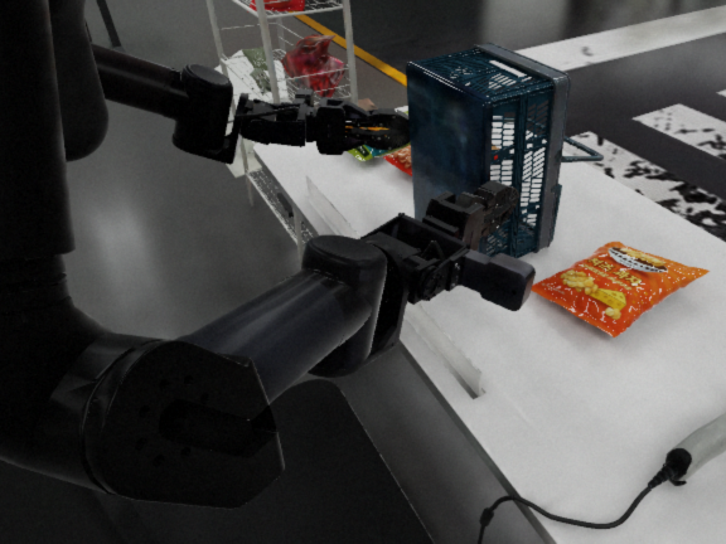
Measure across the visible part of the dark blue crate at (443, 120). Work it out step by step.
Real size ~ 30.0 cm
Edge pixels: (410, 155), (584, 145)
Apparent size = sqrt((584 - 410)**2 + (155 - 145)**2) = 174 px
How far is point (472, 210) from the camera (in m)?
0.649
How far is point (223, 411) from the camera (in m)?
0.301
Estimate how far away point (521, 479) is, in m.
0.628
